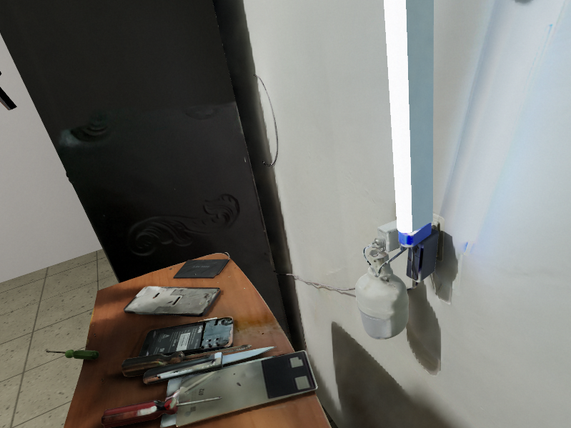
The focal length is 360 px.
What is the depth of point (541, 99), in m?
0.303
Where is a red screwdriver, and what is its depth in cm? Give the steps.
Pixel: (114, 416)
Endpoints: (101, 419), (220, 396)
Size in the image = √((220 − 101)² + (419 − 396)²) = 121 px
Physical size ≈ 13.1 cm
Depth = focal length × physical size / size in the image = 360 × 13.1 / 121 = 39.0 cm
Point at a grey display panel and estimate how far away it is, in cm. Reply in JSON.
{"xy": [235, 389], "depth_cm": 41.9}
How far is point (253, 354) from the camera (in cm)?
45.6
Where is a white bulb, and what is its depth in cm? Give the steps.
Pixel: (377, 308)
Endpoints: (358, 308), (407, 295)
Size in the image = √((407 − 358)² + (308 − 295)²) = 51 px
Physical size ≈ 7.2 cm
Depth = focal length × physical size / size in the image = 360 × 7.2 / 51 = 50.8 cm
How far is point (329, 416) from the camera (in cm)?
121.4
